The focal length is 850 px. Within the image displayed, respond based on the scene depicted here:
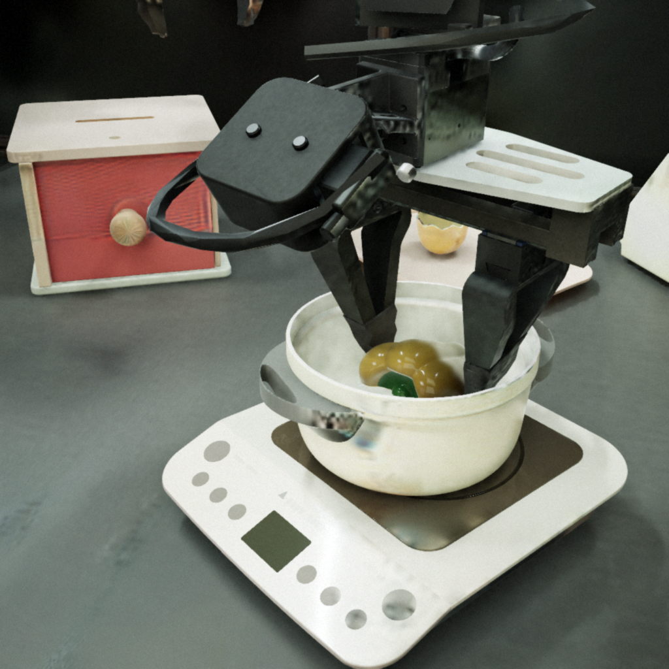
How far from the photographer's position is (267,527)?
36.8 cm

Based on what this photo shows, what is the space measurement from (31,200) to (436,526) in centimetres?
39.2

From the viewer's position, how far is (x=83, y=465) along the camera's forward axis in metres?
0.452

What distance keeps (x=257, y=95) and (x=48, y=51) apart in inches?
28.10

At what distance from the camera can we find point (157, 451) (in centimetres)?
46.4

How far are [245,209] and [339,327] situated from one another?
164 mm

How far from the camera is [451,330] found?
0.436 meters

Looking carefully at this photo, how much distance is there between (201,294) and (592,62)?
41.9cm

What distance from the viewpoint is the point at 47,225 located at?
61.4 cm

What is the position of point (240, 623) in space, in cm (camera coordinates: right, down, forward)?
(-3.9, 12.1, 35.7)

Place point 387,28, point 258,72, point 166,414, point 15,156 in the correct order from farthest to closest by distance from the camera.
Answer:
point 258,72
point 387,28
point 15,156
point 166,414

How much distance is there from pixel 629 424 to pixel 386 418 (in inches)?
8.15

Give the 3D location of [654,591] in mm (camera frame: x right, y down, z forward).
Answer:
(140, 113, 374)

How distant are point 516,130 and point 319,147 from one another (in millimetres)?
600

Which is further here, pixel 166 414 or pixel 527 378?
pixel 166 414

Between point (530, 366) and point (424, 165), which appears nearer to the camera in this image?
point (424, 165)

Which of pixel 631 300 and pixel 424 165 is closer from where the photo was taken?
pixel 424 165

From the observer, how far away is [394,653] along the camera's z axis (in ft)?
1.020

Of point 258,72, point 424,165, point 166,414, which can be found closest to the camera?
point 424,165

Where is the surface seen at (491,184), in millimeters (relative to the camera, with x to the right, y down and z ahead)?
(56, -53, 303)

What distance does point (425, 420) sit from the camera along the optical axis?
34.2 centimetres

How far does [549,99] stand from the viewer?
0.797 m

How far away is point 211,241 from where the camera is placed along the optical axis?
25.1cm
